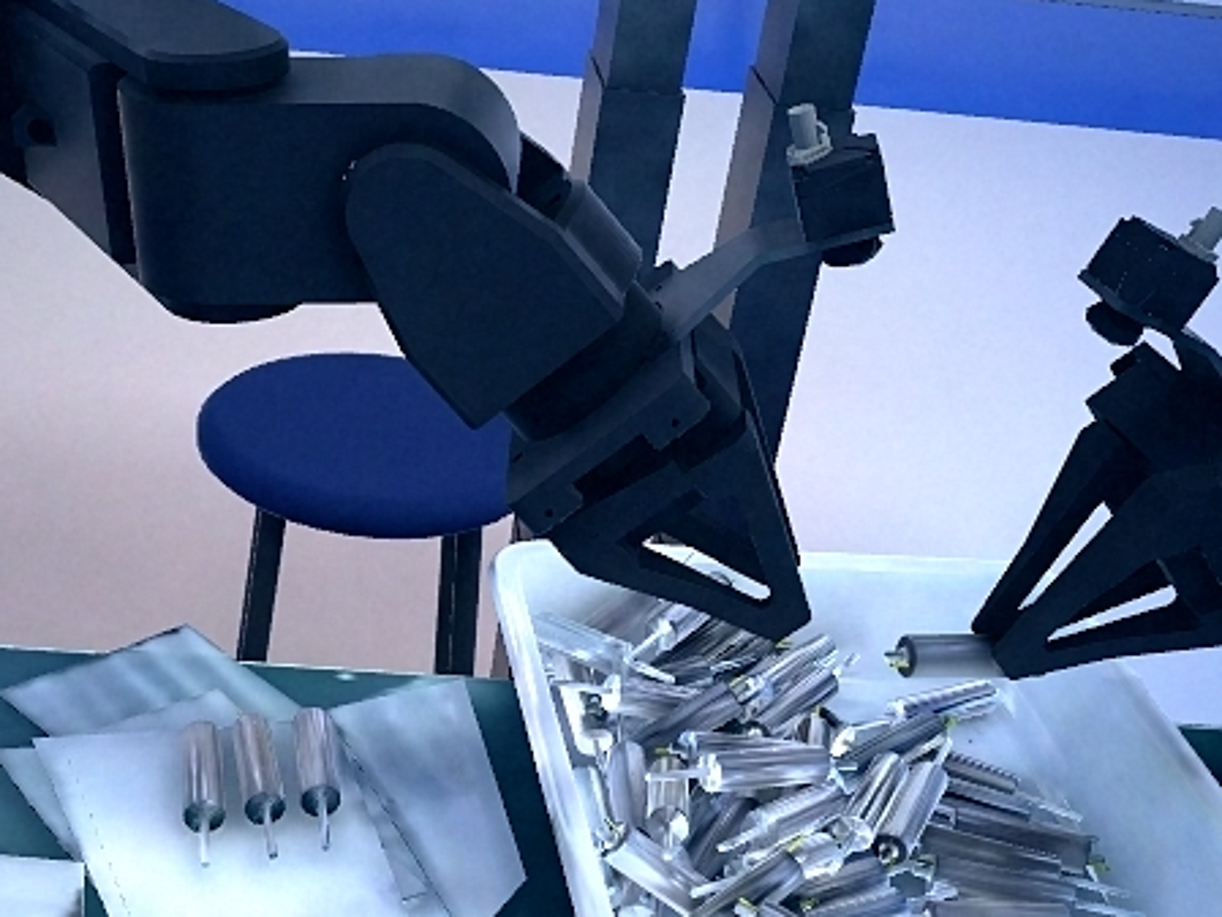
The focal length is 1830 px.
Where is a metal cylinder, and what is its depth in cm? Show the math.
Pixel: (964, 659)
Endpoints: (885, 655), (989, 655)
Size in pixels = 989 - 885 = 104 px
True size ≈ 3.5 cm
Depth = focal length · true size / size in pixels = 1830 · 3.5 / 104 = 61.6 cm
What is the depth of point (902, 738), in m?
0.71
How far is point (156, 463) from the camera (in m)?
2.49
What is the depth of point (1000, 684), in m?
0.79
